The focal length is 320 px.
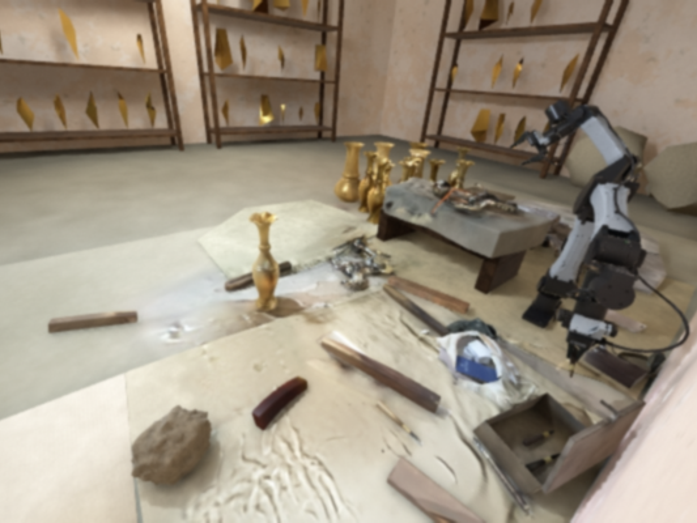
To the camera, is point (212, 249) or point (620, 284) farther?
point (212, 249)

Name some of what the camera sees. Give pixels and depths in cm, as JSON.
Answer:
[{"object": "long wooden block", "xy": [395, 379], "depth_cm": 75.0}, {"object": "thick grey slab", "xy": [458, 222], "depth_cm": 116.2}, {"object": "flat brown block", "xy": [424, 490], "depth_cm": 57.5}, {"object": "white cloth bag", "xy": [496, 391], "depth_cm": 78.0}, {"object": "open box", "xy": [506, 434], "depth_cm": 70.2}]

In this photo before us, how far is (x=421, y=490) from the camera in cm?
57.5

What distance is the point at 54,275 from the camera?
104.7cm

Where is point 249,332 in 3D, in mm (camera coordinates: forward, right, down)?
(895, -282, 200)

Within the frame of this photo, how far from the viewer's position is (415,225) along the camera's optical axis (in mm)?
1334

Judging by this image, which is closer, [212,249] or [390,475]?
[390,475]

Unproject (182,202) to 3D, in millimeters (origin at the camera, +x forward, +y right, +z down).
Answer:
(1738, -923, -329)

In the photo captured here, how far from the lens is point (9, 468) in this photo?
53.9cm

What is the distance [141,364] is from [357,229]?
1.013 meters

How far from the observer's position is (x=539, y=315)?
1071mm

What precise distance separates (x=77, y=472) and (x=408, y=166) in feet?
4.873

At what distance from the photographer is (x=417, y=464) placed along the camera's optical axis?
629 millimetres

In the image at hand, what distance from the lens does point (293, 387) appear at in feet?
2.384

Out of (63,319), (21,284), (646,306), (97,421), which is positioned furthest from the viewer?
(646,306)

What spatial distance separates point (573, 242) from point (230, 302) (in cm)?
102.1

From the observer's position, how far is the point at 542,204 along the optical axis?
1.908m

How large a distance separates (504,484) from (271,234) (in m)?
1.181
